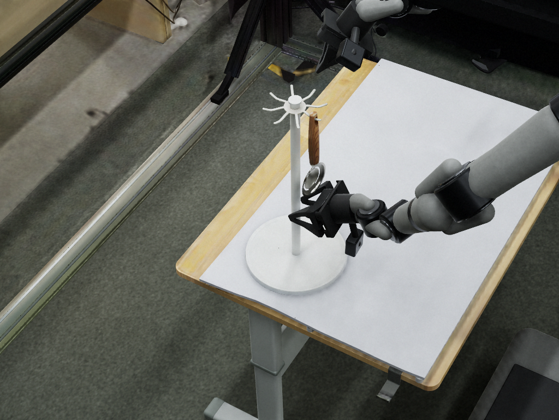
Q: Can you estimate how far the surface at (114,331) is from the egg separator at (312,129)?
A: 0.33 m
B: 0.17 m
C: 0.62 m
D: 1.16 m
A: D
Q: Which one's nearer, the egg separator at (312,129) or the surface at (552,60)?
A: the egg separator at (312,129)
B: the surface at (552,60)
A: A
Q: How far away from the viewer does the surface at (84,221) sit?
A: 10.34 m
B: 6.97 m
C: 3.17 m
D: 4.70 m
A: C
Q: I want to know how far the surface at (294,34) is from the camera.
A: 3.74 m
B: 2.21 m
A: A
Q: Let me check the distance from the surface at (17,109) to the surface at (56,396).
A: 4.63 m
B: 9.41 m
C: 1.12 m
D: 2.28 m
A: C
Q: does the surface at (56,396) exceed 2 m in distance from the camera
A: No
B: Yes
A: B
